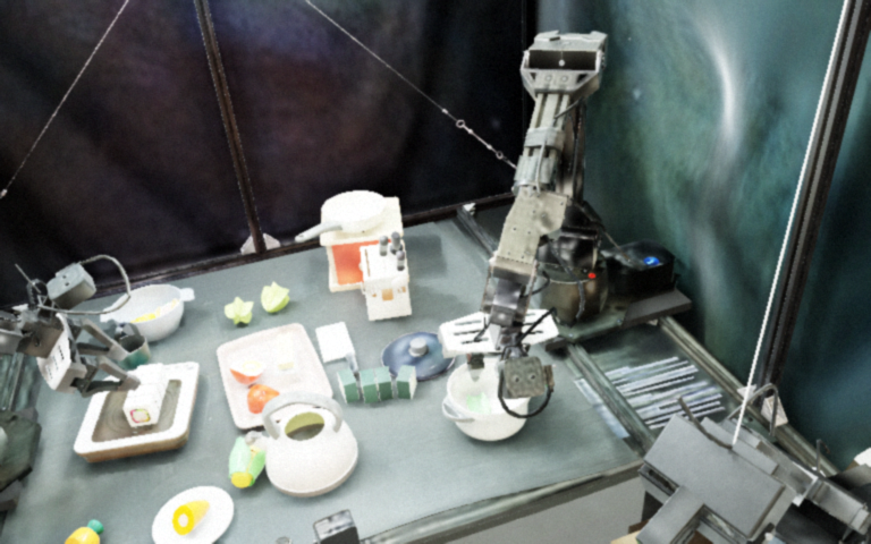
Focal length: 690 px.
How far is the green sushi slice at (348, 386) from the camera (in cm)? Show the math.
Physical size ≈ 5.0 cm
Endpoints: (344, 369), (352, 402)
Size in the image = sqrt((352 - 344)^2 + (402 - 369)^2) = 34 px
Distance from the camera = focal length * physical size / size in the image = 690 * 5.0 / 34 = 101.5 cm
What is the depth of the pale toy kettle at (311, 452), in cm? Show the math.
Physical size ≈ 14.4 cm
Endpoints: (274, 397), (335, 488)
Size in the image = sqrt((335 - 274)^2 + (488 - 397)^2) = 110 px
Distance from the camera = focal length * physical size / size in the image = 690 * 14.4 / 110 = 90.3 cm
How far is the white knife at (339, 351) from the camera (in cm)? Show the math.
Physical size ≈ 5.3 cm
Endpoints: (322, 356), (353, 347)
Size in the image = sqrt((353 - 322)^2 + (356 - 347)^2) = 32 px
Distance from the camera = focal length * physical size / size in the image = 690 * 5.3 / 32 = 114.3 cm
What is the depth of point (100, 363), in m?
0.88
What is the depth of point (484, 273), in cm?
131.8
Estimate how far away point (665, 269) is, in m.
1.16
